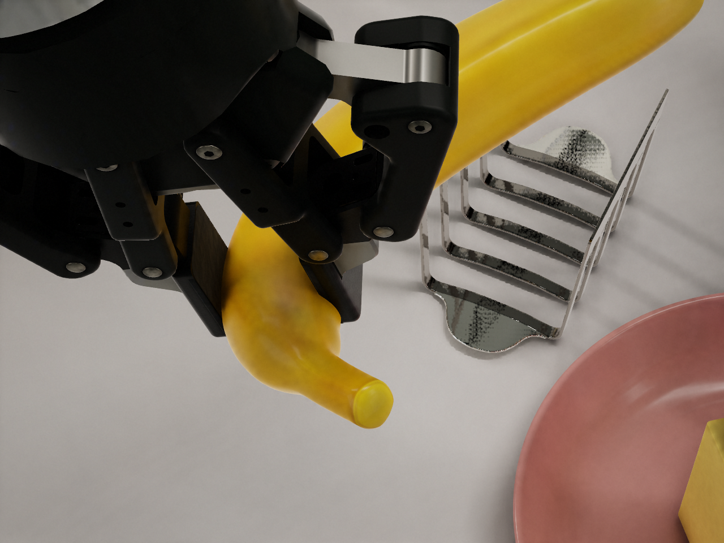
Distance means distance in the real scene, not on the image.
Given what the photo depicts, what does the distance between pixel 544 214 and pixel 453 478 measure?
126 millimetres

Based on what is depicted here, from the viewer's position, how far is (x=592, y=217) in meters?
0.874

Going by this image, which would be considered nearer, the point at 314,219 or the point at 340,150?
the point at 314,219

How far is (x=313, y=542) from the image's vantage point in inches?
31.01

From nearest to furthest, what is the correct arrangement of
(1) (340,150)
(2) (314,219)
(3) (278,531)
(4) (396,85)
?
(4) (396,85) → (2) (314,219) → (1) (340,150) → (3) (278,531)

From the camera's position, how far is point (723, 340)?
0.829 m

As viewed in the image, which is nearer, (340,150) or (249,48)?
(249,48)

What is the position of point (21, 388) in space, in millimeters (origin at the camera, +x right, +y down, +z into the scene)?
(-124, 43, 819)

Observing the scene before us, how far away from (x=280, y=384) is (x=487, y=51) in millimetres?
121

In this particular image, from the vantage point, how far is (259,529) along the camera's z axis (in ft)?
2.591

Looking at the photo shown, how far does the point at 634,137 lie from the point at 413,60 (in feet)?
1.340

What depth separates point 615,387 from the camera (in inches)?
32.08

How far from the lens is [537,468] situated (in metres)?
0.784

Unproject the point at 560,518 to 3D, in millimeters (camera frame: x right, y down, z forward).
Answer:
(69, 86, 787)

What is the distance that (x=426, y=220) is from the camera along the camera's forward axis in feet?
2.715

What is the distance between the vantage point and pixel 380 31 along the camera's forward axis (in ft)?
1.684

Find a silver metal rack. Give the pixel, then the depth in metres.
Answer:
[474, 310], 0.844 metres

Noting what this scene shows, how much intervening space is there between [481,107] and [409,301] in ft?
0.756
